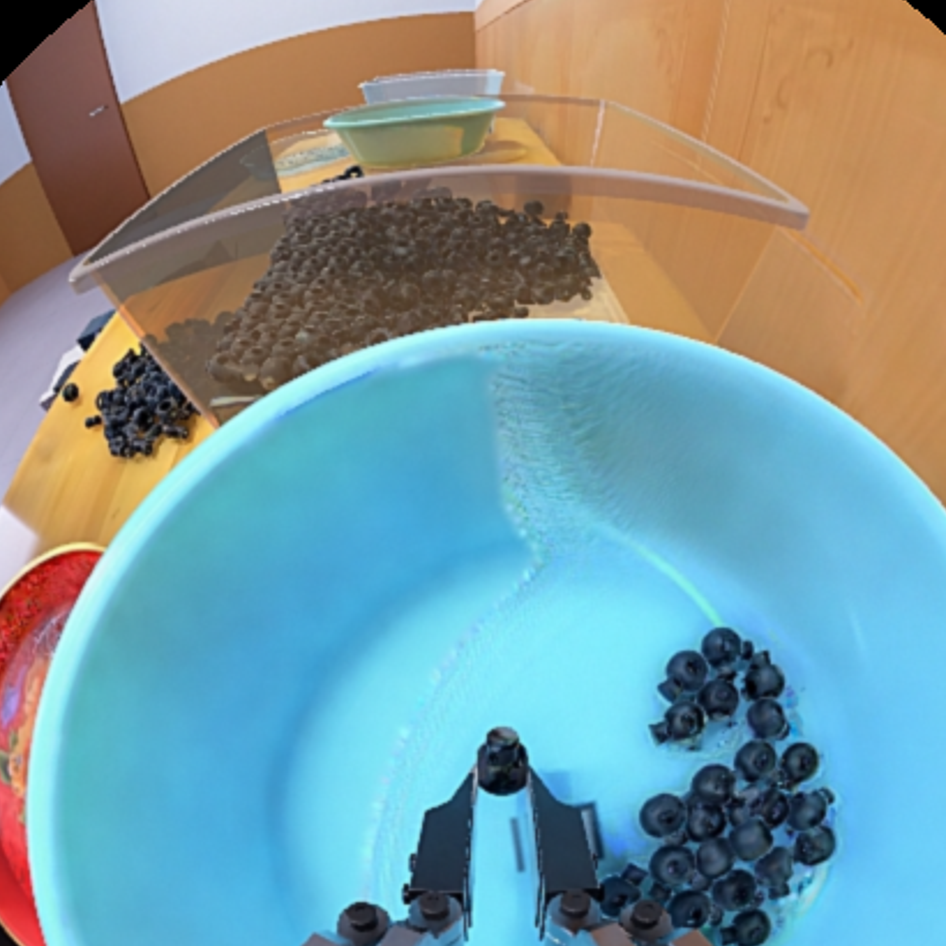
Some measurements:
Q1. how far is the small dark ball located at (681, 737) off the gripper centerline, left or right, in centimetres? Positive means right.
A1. +6.6

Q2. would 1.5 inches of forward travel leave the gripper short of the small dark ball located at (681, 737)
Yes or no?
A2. No

